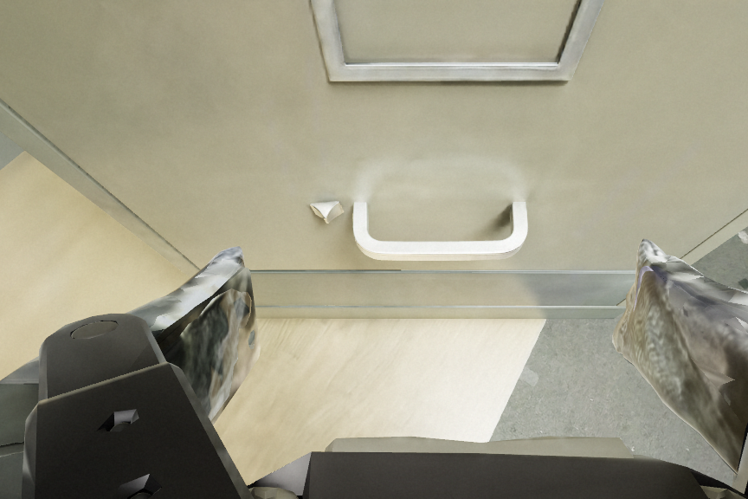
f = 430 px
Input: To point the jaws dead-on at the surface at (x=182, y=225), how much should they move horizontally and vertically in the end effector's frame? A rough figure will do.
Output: Left: 15 cm, then down: 2 cm.
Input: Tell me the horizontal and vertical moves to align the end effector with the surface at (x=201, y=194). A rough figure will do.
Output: Left: 12 cm, then up: 0 cm.
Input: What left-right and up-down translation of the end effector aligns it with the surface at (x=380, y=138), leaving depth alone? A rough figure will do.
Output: Left: 2 cm, then up: 3 cm.
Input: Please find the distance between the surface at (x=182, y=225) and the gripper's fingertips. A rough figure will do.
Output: 21 cm.
